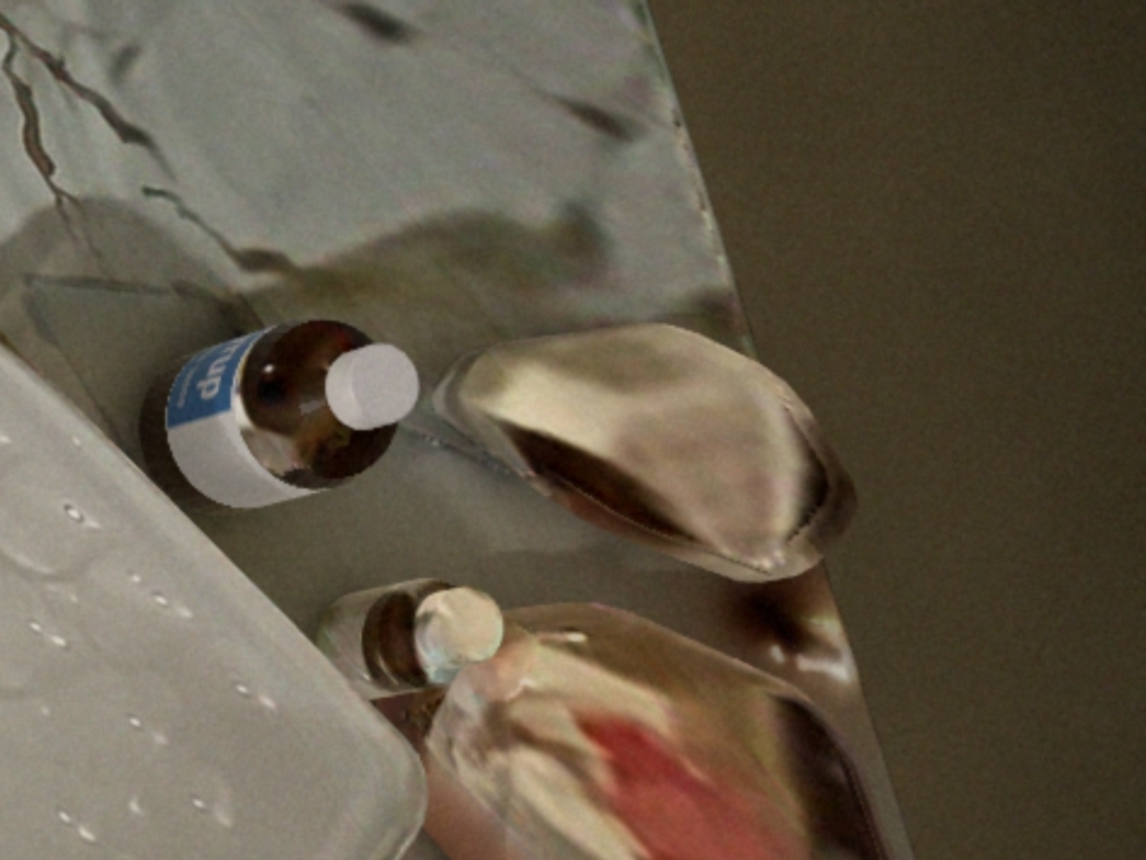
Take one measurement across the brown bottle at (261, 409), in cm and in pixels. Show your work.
True span ~ 6.4 cm
Edges: (241, 338), (287, 500)
Apparent span = sqrt((287 - 241)**2 + (500 - 338)**2) = 168 px
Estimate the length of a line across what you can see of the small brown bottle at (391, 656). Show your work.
True span ~ 4.3 cm
Edges: (381, 588), (398, 694)
Apparent span = sqrt((398 - 381)**2 + (694 - 588)**2) = 107 px
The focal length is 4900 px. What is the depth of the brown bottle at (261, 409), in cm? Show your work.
Distance from the camera = focal length * true span / apparent span = 4900 * 6.4 / 168 = 186.7 cm
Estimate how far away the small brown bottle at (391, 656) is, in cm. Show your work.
Distance from the camera = focal length * true span / apparent span = 4900 * 4.3 / 107 = 196.9 cm
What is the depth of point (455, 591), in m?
1.881
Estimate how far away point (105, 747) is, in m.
1.765
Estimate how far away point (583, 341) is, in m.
1.993
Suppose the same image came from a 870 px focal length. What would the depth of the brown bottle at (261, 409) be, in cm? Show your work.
Distance from the camera = focal length * true span / apparent span = 870 * 6.4 / 168 = 33.1 cm
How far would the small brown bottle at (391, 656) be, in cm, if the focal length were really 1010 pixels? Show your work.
Distance from the camera = focal length * true span / apparent span = 1010 * 4.3 / 107 = 40.6 cm
